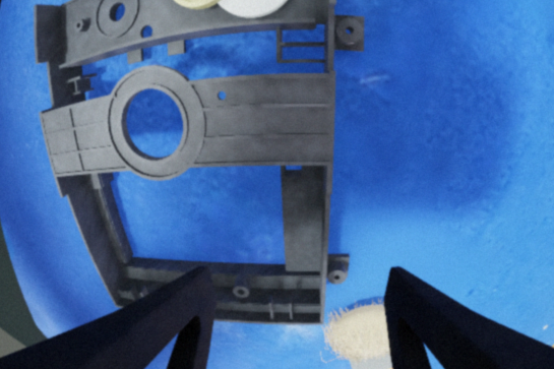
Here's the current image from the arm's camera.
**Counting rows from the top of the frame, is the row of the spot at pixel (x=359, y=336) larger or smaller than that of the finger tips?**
Larger.

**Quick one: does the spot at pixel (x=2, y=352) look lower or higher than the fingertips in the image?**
Lower.

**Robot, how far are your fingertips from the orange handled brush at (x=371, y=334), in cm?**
Approximately 10.3 centimetres.

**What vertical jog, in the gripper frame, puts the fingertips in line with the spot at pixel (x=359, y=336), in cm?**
Down 8.5 centimetres.

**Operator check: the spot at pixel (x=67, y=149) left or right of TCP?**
Left.

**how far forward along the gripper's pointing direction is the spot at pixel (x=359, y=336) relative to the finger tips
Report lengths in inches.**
Approximately 1.8 inches.

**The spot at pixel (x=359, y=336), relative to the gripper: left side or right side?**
Right.

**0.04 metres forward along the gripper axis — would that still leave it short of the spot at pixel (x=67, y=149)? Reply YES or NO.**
NO.

